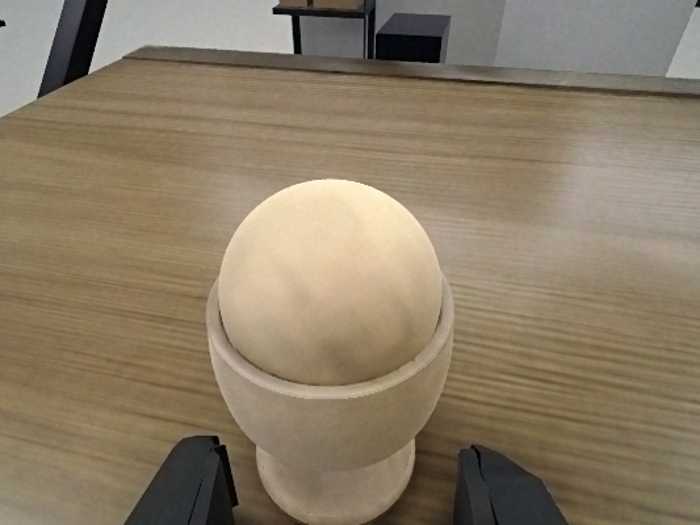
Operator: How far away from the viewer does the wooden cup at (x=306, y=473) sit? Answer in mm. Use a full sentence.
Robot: Measured from the camera, the wooden cup at (x=306, y=473) is 112 millimeters away.
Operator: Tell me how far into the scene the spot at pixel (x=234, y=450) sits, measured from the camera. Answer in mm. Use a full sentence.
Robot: The depth at the spot at pixel (x=234, y=450) is 126 millimeters.
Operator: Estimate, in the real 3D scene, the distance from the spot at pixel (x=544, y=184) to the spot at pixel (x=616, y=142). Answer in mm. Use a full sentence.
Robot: Measured in 3D, the distance from the spot at pixel (x=544, y=184) to the spot at pixel (x=616, y=142) is 74 millimeters.
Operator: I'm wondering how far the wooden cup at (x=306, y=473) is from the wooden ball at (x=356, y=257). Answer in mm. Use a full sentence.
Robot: The actual distance between the wooden ball at (x=356, y=257) and the wooden cup at (x=306, y=473) is close to 67 millimeters.
